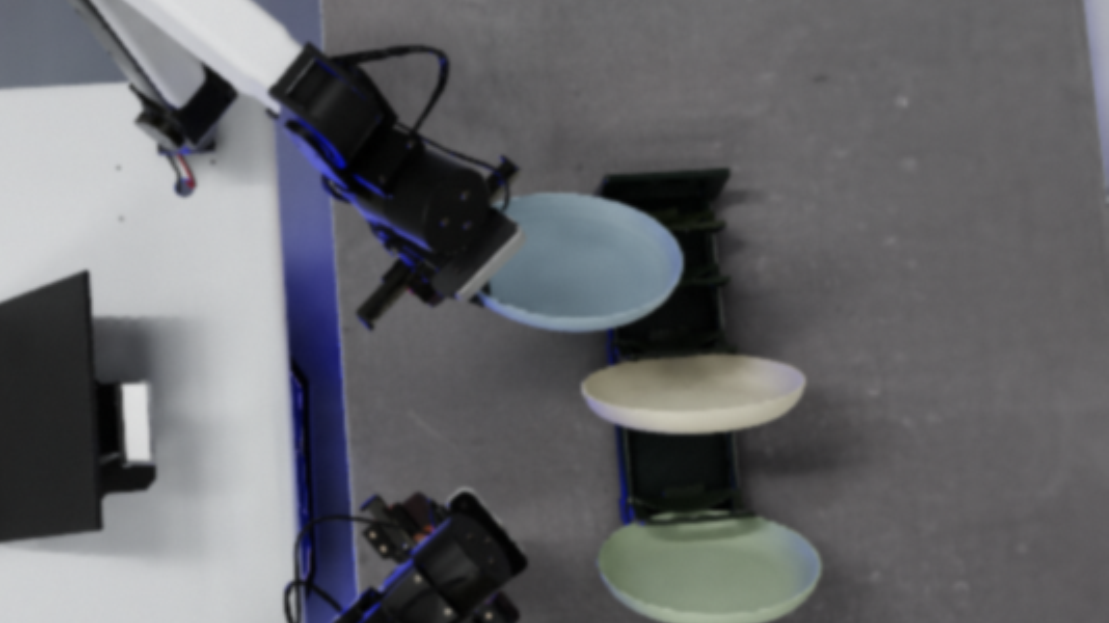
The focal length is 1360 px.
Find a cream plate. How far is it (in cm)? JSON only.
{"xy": [711, 383], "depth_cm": 128.4}
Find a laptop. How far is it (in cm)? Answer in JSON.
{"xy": [5, 424], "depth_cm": 123.5}
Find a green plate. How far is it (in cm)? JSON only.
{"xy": [638, 567], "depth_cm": 123.8}
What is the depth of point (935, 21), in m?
1.368
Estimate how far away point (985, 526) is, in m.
1.309
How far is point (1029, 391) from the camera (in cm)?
132.7
